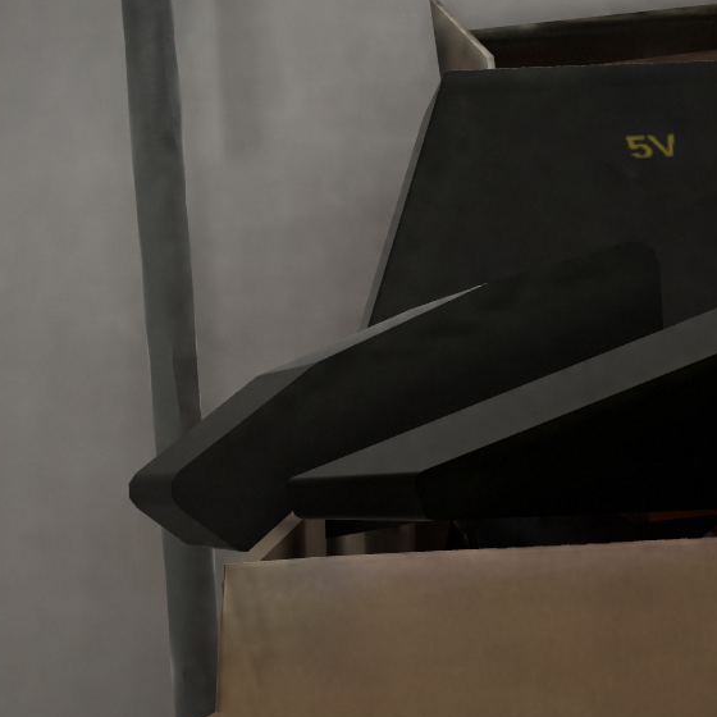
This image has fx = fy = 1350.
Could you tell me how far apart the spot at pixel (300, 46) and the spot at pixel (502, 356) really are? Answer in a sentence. The distance separating the spot at pixel (300, 46) and the spot at pixel (502, 356) is roughly 442 mm.
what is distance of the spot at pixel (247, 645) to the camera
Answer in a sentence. The z-distance from the camera to the spot at pixel (247, 645) is 200 mm.
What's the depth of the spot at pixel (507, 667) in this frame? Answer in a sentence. In camera coordinates, the spot at pixel (507, 667) has a depth of 197 mm.
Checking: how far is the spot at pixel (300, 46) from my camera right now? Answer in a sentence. The spot at pixel (300, 46) has a depth from the camera of 673 mm.
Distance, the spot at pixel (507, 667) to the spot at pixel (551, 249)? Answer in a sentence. The distance from the spot at pixel (507, 667) to the spot at pixel (551, 249) is 167 mm.
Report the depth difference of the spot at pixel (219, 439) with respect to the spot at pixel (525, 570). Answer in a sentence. The range offset of the spot at pixel (219, 439) beyond the spot at pixel (525, 570) is 70 mm.
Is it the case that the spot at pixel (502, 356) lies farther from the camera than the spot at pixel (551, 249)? No
